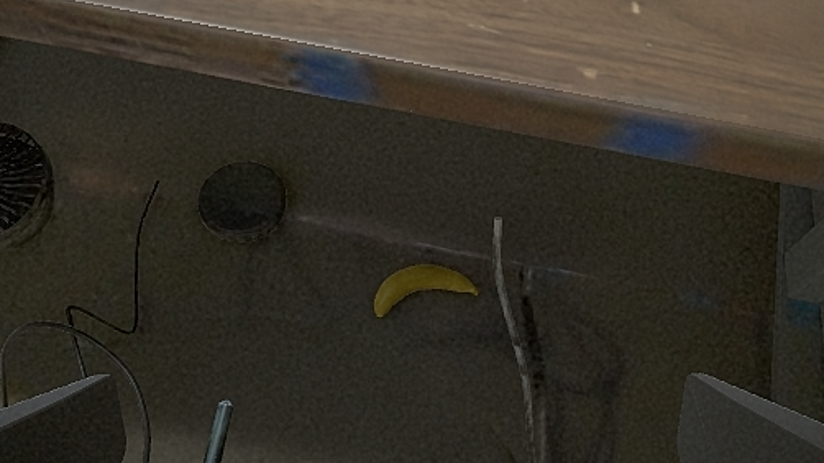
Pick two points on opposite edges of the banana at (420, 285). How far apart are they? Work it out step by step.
Real size ~ 13.7 cm
Opposite edges: (376, 295), (464, 276)
Apparent size = sqrt((464 - 376)**2 + (295 - 276)**2) = 90 px
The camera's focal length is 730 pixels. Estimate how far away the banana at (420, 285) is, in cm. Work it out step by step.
Depth = focal length * real size / apparent size = 730 * 13.7 / 90 = 111.1 cm
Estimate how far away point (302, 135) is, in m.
1.249
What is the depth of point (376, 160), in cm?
123.3
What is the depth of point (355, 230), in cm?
116.4
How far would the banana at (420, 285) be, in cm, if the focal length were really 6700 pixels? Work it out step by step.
Depth = focal length * real size / apparent size = 6700 * 13.7 / 90 = 1019.9 cm
